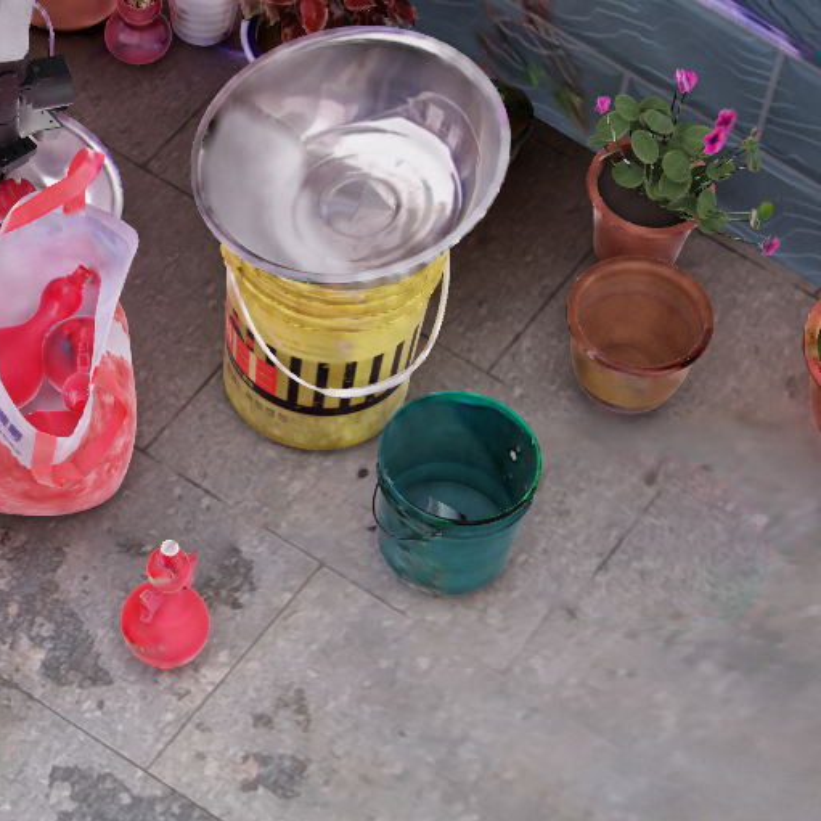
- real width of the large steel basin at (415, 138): 1.3 feet
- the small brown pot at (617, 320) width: 0.7 feet
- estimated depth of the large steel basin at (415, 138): 14.4 feet
